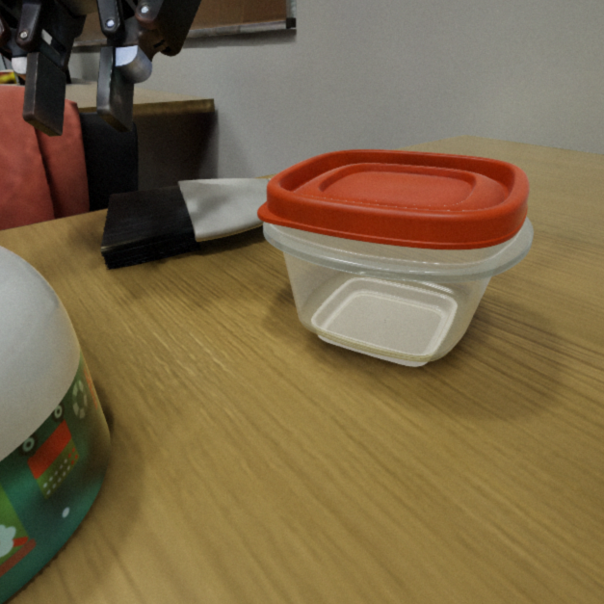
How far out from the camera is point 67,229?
391 mm

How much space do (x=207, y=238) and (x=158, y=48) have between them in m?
0.126

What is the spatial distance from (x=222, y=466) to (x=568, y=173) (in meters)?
0.561

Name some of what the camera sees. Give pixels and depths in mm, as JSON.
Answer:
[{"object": "red lid", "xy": [390, 183], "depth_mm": 223}, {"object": "clear food container", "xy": [427, 307], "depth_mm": 184}]

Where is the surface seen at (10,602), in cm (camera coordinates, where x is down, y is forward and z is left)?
(8.6, 12.8, 8.4)

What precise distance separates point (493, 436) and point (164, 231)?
25.6cm

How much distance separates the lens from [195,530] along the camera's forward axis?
0.147 meters

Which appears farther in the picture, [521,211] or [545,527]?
[521,211]

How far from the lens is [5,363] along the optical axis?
0.117 meters

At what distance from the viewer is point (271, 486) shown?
6.34 inches

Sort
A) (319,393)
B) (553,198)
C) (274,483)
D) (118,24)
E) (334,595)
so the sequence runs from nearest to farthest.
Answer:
(334,595), (274,483), (319,393), (118,24), (553,198)

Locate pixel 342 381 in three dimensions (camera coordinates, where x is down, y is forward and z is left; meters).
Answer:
(0.038, 0.211, -0.019)

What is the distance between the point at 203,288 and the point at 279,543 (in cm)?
18.3

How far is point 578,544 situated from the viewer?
0.464 ft

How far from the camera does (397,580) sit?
132 millimetres

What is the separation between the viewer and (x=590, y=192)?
1.562 ft

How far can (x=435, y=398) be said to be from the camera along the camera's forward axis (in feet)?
0.658

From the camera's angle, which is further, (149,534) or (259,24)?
(259,24)
